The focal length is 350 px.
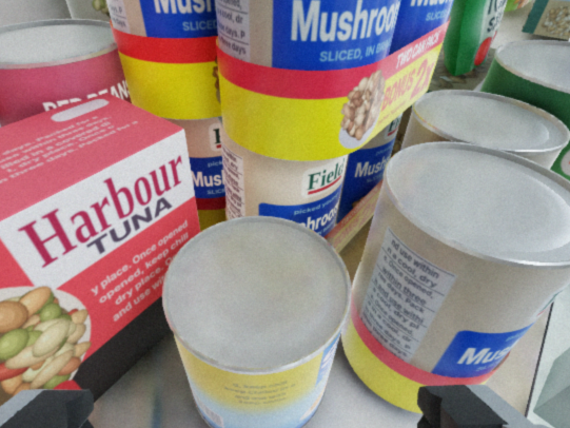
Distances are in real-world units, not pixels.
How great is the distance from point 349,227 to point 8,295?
194 millimetres

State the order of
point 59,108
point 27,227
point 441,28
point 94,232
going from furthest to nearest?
point 441,28 > point 59,108 > point 94,232 > point 27,227

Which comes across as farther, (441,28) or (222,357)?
(441,28)

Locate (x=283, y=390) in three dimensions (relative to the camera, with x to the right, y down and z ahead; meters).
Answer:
(-0.001, 0.064, 0.128)

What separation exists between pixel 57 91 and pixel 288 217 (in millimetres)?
125

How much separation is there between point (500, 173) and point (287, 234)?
3.69 inches

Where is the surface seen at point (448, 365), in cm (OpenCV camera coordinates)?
(6.6, 6.2, 14.6)

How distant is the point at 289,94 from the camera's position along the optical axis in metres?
0.129

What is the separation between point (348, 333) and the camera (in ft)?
0.616

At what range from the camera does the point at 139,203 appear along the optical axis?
141 mm

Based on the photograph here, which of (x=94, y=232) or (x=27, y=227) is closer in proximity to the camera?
(x=27, y=227)

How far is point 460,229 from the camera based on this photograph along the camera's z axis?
11.9cm

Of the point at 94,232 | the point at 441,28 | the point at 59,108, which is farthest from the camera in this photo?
the point at 441,28

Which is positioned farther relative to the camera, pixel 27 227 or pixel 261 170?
pixel 261 170

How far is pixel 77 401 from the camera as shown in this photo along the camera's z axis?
74 mm

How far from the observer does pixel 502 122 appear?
187 mm

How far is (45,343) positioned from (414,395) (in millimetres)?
160

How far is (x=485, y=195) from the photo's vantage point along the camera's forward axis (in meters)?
0.135

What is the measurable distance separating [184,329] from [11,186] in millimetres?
76

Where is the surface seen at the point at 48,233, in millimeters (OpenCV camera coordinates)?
(-80, 7, 113)

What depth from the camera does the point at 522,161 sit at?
15.4 cm

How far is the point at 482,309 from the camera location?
0.401ft

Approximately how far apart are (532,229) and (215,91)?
14.2cm
